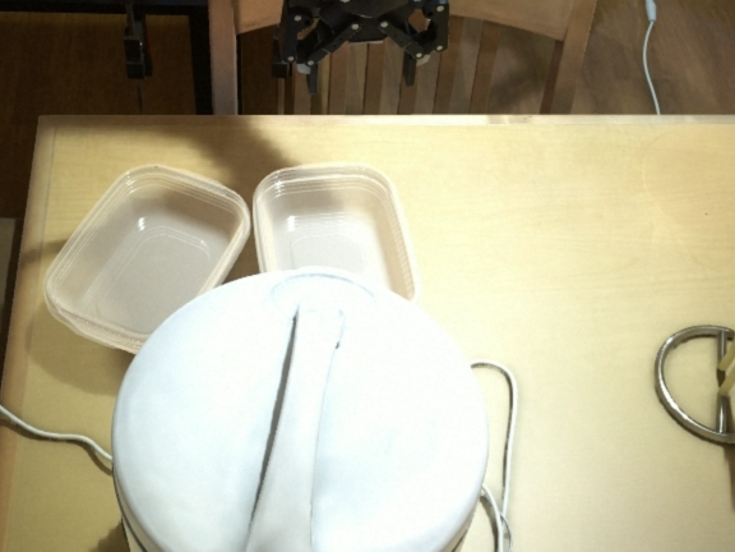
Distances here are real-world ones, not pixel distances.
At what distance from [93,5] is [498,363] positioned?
742 mm

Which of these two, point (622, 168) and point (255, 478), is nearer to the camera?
point (255, 478)

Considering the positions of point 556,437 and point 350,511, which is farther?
point 556,437

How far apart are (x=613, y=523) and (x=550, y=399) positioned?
13.5 centimetres

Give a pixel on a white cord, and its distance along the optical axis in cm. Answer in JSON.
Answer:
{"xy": [500, 516], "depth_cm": 94.9}

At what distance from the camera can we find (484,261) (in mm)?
1132

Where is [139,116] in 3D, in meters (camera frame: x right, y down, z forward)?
(-0.262, -0.183, 1.219)

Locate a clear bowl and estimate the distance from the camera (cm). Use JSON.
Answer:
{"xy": [147, 251], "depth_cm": 108.5}

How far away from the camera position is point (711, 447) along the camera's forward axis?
101.7 cm

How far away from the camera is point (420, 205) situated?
117.2 cm

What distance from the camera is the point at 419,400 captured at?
0.749m

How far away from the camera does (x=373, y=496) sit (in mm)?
703

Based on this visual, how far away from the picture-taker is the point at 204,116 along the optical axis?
1227 mm

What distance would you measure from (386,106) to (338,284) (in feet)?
5.283

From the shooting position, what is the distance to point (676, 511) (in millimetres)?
974

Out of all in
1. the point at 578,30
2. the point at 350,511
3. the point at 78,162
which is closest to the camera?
the point at 350,511

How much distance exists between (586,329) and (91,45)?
5.492ft

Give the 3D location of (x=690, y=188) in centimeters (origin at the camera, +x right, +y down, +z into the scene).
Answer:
(37.3, -10.1, 122.0)

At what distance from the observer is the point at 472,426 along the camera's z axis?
0.739m
